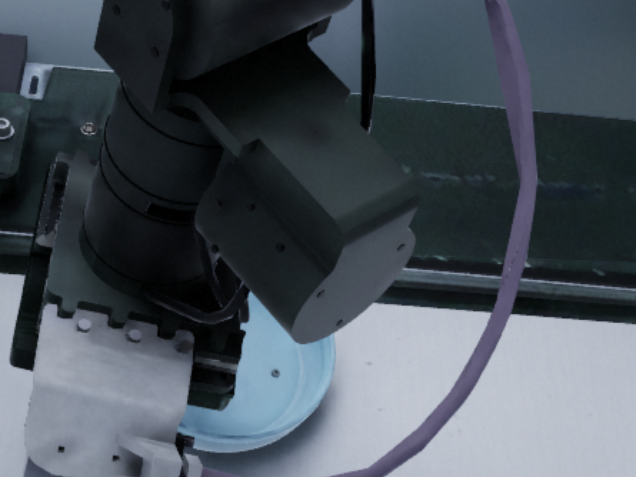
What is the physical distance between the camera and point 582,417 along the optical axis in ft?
2.744

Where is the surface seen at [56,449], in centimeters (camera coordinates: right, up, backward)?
(-9.4, -7.6, -62.0)

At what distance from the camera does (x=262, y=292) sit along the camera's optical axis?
1.932ft

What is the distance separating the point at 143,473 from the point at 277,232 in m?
0.108

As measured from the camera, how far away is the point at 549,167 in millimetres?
966

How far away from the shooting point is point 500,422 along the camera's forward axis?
828 mm

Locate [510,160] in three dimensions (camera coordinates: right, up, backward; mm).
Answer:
(108, 44, -967)

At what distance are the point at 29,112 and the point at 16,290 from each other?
117 mm

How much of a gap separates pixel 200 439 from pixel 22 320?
0.428ft

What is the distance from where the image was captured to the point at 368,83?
1.975 ft

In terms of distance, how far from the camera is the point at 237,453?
795mm

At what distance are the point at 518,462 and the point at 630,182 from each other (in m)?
0.220

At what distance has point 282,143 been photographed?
0.572 m

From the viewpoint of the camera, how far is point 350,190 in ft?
1.860

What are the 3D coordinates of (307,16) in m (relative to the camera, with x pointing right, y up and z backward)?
(-0.003, 0.074, -0.570)

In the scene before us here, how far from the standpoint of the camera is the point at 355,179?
0.570 metres
